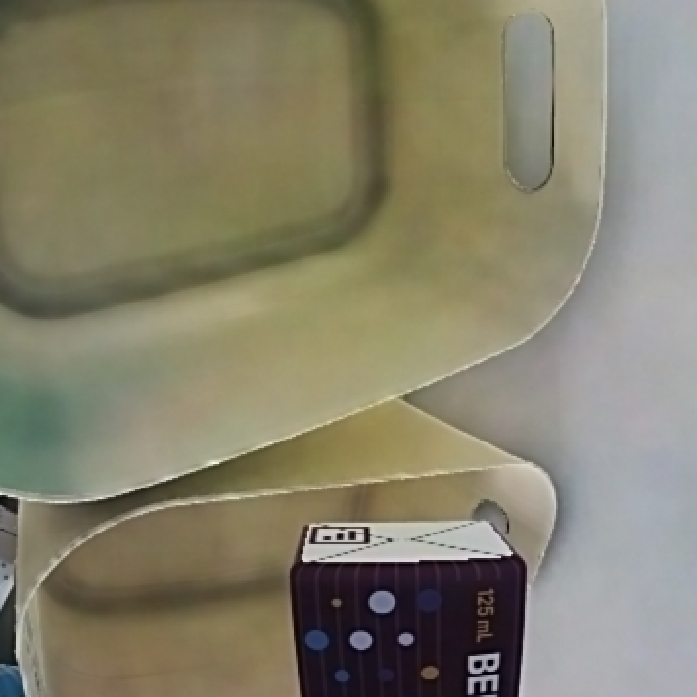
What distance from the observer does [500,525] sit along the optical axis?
0.304 m

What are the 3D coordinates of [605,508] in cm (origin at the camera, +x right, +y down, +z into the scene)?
(12.4, 7.9, 24.1)

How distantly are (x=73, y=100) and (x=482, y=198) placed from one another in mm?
192

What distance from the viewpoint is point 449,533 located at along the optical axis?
126 millimetres

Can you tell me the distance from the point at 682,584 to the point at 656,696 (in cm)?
7.1

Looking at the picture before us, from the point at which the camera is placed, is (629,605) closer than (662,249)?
No

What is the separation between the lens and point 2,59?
0.185m

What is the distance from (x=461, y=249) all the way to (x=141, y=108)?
6.38 inches

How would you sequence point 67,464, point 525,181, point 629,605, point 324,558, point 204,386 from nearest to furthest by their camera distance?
point 324,558 → point 67,464 → point 204,386 → point 629,605 → point 525,181

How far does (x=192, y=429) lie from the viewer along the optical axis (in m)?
0.154

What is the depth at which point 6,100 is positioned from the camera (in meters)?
0.192

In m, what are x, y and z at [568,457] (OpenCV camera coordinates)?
(0.110, 0.055, 0.260)

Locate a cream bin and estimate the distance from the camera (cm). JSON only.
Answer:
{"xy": [290, 159], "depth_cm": 27.3}

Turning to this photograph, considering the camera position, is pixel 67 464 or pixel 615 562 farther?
pixel 615 562

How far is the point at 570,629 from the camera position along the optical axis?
0.855ft

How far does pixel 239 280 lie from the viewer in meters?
0.265

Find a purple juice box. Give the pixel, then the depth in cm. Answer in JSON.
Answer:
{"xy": [437, 694], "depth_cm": 10.7}

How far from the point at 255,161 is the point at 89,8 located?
0.371 feet

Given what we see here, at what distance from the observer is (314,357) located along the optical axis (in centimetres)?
19.2
